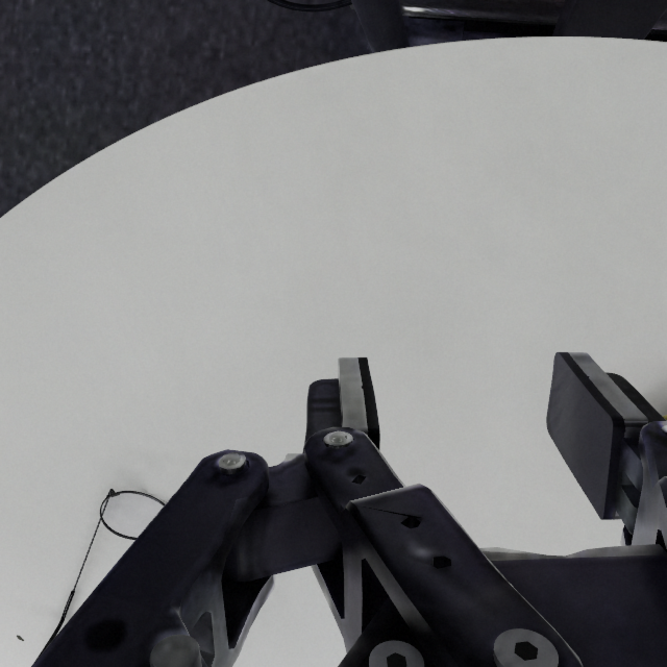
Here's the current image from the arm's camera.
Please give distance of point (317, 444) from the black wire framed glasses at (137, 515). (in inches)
14.7 inches
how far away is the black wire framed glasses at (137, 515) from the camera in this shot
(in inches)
18.0 inches
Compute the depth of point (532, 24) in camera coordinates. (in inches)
39.8 inches
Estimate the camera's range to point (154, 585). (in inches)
3.6 inches
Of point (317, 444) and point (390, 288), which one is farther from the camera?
point (390, 288)
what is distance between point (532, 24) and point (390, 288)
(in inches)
29.4 inches
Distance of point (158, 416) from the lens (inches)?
18.8 inches
